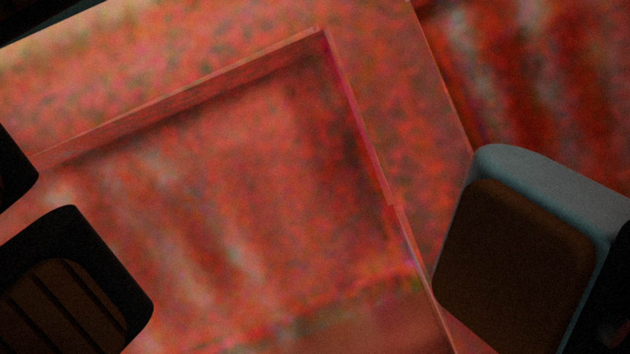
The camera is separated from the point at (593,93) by 138 mm.
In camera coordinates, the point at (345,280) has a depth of 141 mm.
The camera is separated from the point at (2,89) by 131 mm.
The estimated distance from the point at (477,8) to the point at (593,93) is 27 mm.
